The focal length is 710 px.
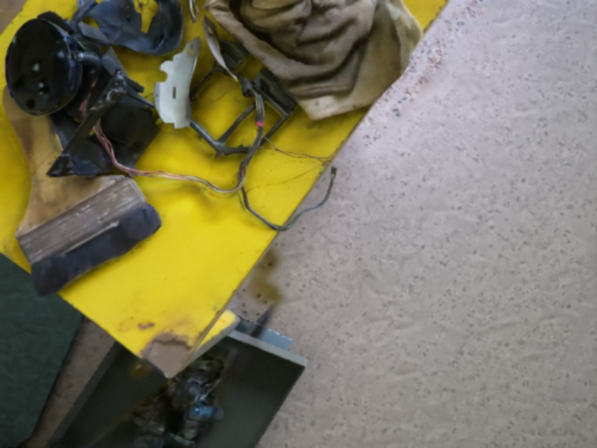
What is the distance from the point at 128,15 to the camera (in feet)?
2.22

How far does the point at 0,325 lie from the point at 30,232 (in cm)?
53.6

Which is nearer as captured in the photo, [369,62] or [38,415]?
[369,62]

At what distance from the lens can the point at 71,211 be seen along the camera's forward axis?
647 millimetres

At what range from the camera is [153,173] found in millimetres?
650

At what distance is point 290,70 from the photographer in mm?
643

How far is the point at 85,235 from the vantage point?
649 millimetres

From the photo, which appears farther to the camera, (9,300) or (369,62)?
(9,300)

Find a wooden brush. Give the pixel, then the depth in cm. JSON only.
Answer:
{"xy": [76, 207], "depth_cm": 64.7}

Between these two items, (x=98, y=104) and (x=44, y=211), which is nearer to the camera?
(x=98, y=104)

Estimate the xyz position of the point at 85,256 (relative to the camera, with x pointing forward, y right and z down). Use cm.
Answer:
(65.3, -19.5, 3.0)

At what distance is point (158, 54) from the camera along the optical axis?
66.2 cm

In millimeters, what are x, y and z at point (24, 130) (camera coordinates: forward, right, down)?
(658, -253, -86)

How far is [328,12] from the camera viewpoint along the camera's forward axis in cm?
64.6

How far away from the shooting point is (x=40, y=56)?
2.029ft

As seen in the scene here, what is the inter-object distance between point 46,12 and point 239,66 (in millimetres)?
182

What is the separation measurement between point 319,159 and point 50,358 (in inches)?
26.63

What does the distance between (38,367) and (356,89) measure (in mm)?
736

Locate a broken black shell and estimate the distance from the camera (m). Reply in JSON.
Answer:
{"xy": [108, 20], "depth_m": 0.670}
